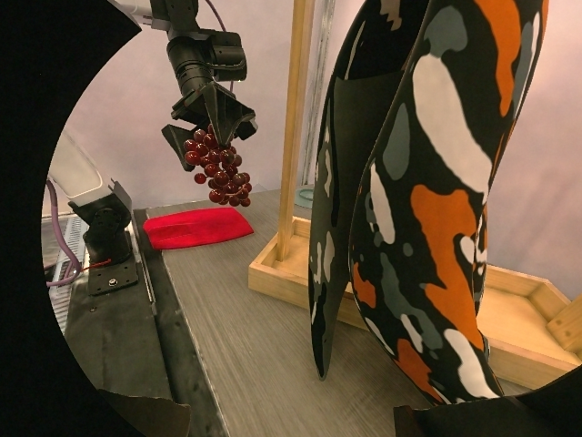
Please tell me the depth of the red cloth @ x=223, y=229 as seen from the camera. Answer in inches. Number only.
22.7

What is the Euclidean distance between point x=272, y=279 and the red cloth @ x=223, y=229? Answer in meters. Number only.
0.258

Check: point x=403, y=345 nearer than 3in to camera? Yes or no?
No.

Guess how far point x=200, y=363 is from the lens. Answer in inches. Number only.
11.8

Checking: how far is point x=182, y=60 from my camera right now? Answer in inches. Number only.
13.3

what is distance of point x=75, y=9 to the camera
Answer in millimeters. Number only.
12

